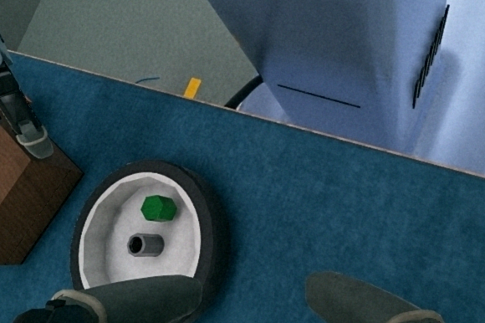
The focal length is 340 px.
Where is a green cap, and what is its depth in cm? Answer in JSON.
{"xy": [150, 212], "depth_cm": 26.7}
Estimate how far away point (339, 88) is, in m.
0.46
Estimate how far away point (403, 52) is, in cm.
40.1
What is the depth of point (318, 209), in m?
0.25
